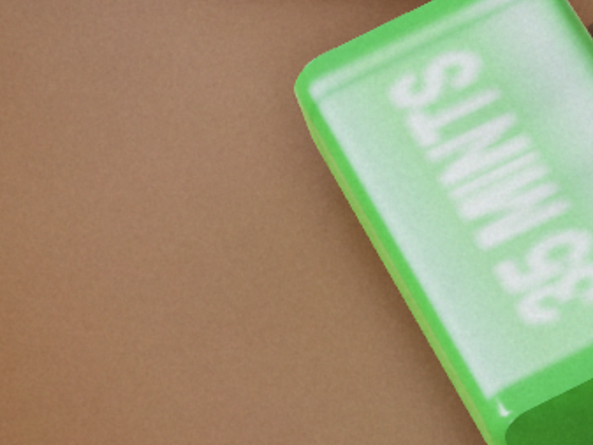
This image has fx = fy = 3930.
Q: What is the distance between pixel <402, 164> and pixel <449, 164>, measured point to point, in mm?
A: 8 mm.
Q: Need depth of pixel <539, 391> from the camera. Give it in mm.
A: 604 mm.
Q: Q: distance between pixel <509, 262> and pixel <426, 65>, in mm?
A: 45 mm.
Q: What's the z-distance of pixel <509, 262> from the camera, in mm?
A: 620 mm.
Q: Pixel <402, 164> is how far from the camera, in mm?
A: 638 mm.
Q: Depth to pixel <426, 65>, please. Give it in mm.
A: 650 mm.
Q: Distance, pixel <456, 372> to pixel <539, 391>, in mm?
A: 17 mm.
